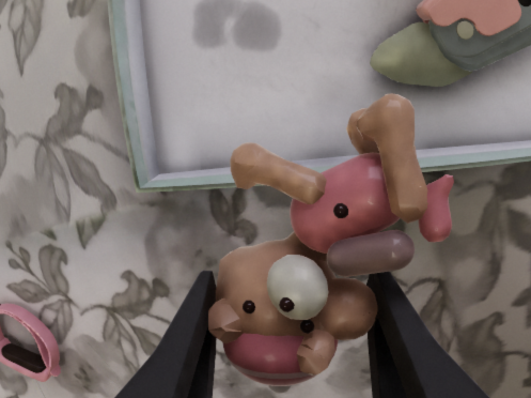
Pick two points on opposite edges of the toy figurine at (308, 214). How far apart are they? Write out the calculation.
Real size ≈ 5.1 cm
Edge pixels: (273, 153), (372, 326)
Size in pixels = sqrt((372 - 273)^2 + (326 - 153)^2) = 199 px
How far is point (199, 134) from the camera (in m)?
0.204
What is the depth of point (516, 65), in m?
0.188
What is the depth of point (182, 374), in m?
0.078
